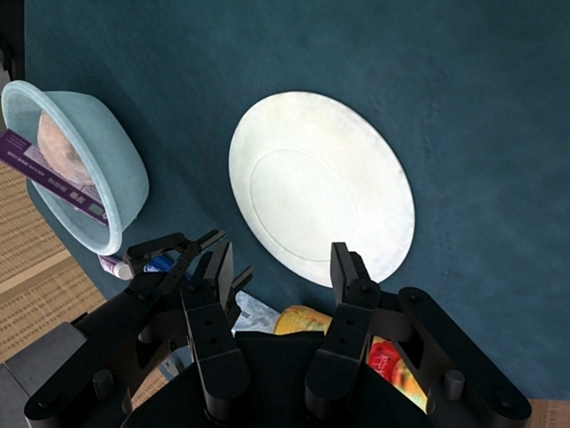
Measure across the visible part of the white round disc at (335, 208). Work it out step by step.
Actual size ≈ 19.9 cm
Edge pixels: (256, 103), (387, 277)
Apparent size = √((387 − 256)² + (277 − 103)²) = 218 px
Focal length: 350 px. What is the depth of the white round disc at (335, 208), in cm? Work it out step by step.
Distance from the camera = focal length × actual size ÷ apparent size = 350 × 19.9 ÷ 218 = 31.9 cm
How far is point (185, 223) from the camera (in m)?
0.515
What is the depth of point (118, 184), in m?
0.458
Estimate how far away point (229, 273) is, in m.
0.180
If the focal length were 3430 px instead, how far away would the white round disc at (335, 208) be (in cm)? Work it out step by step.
Distance from the camera = focal length × actual size ÷ apparent size = 3430 × 19.9 ÷ 218 = 313.1 cm
